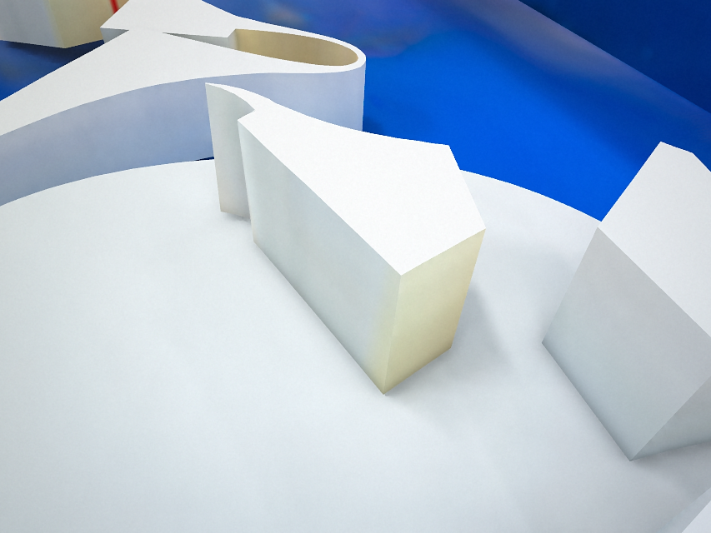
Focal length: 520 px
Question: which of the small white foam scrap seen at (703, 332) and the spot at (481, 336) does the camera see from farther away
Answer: spot at (481, 336)

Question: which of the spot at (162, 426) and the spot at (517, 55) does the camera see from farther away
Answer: spot at (517, 55)

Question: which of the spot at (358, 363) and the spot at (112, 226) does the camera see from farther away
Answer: spot at (112, 226)

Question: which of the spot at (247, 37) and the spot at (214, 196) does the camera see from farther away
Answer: spot at (247, 37)

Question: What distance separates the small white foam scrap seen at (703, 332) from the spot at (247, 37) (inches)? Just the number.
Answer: 27.5

